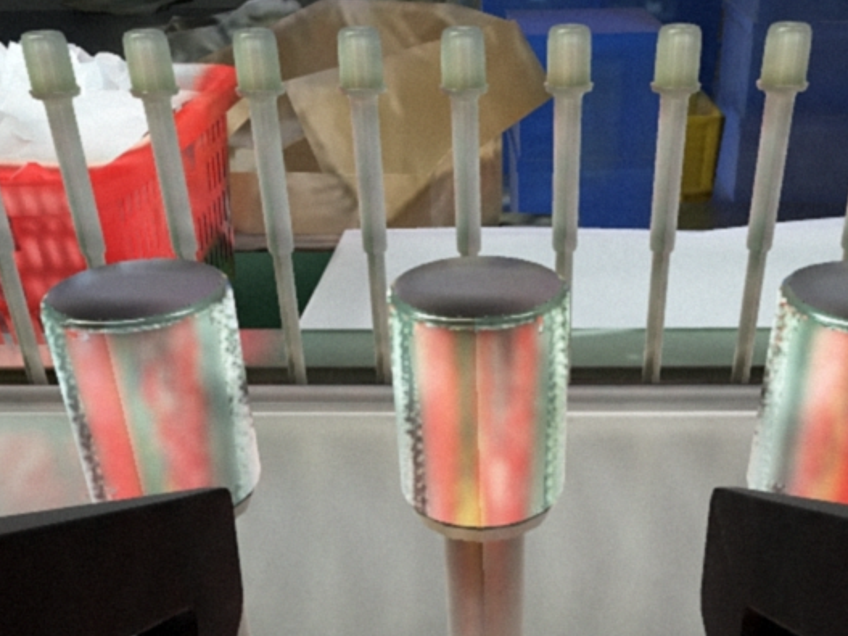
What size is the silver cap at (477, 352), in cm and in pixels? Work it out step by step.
True size ≈ 3.9 cm
Endpoints: (477, 256), (477, 526)
Apparent size = 526 − 256 = 270 px
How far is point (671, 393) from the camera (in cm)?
52.2
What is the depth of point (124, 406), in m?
0.124
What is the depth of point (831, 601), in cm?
6.4
